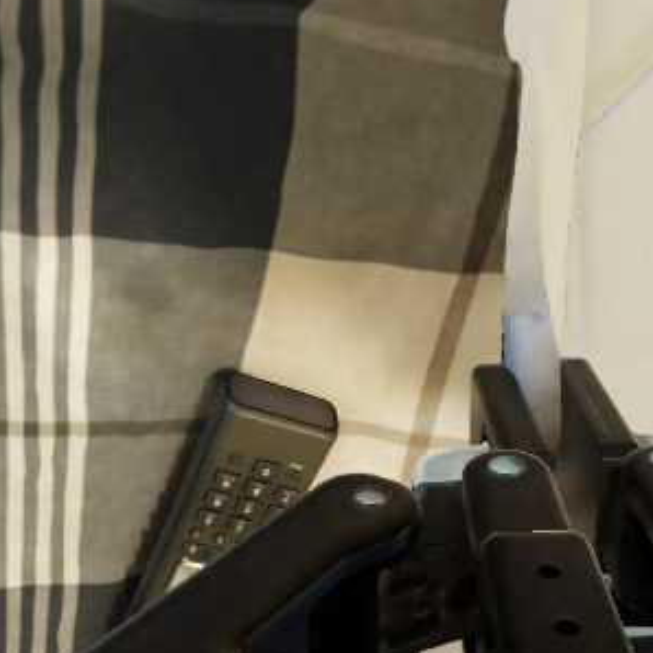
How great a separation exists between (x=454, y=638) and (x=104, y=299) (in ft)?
0.860

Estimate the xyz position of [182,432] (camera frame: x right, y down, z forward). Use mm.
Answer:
(-56, 43, 391)

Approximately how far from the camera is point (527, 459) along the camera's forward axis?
0.413 feet

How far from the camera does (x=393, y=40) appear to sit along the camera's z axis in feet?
1.079

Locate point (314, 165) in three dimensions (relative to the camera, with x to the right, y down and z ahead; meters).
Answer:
(-0.003, -0.055, 0.345)

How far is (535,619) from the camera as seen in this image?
88mm

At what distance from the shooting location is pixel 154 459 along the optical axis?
396 millimetres

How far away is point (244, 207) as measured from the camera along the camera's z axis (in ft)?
1.146

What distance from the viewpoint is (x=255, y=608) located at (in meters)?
0.099

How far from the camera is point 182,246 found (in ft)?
1.159

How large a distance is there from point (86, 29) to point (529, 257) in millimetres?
199

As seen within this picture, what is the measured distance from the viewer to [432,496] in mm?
130

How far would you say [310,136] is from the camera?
1.117ft

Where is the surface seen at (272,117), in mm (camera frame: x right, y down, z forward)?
(-17, -69, 336)
